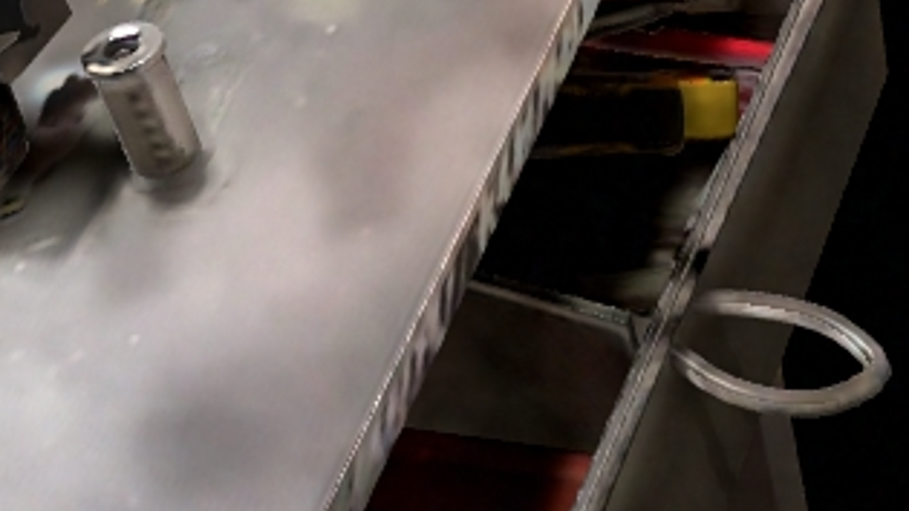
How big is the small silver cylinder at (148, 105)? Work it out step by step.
True size ≈ 3.0 cm
Endpoints: (112, 29), (180, 170)
Apparent size = √((180 − 112)² + (170 − 29)²) = 157 px
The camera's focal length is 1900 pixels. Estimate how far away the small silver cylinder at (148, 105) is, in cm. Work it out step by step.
Distance from the camera = focal length × true size ÷ apparent size = 1900 × 3.0 ÷ 157 = 36.3 cm
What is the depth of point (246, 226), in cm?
34.3
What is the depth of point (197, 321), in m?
0.328
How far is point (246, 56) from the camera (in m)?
0.381
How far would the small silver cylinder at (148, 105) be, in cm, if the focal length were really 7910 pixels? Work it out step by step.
Distance from the camera = focal length × true size ÷ apparent size = 7910 × 3.0 ÷ 157 = 151.1 cm
